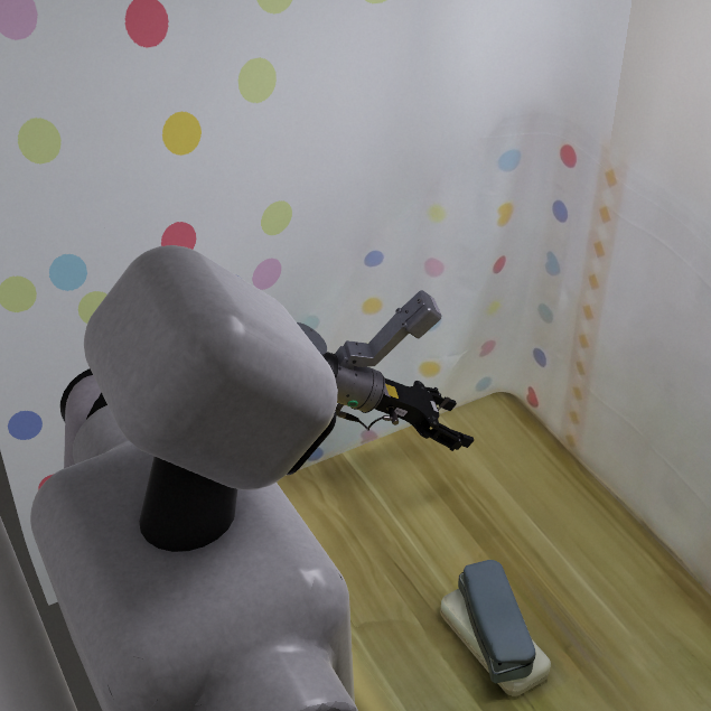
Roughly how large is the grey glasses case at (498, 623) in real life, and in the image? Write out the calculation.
Physical size ≈ 16.0 cm
Opposite edges: (476, 563), (518, 678)
Size in pixels = √((518 − 476)² + (678 − 563)²) = 122 px
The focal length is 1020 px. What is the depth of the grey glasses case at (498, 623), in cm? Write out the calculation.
Distance from the camera = focal length × physical size ÷ size in pixels = 1020 × 16.0 ÷ 122 = 133.8 cm
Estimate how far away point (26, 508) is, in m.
1.439
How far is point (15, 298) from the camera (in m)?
1.197
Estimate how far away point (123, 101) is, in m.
1.085
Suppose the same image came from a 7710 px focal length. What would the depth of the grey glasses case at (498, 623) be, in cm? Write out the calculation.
Distance from the camera = focal length × physical size ÷ size in pixels = 7710 × 16.0 ÷ 122 = 1011.1 cm
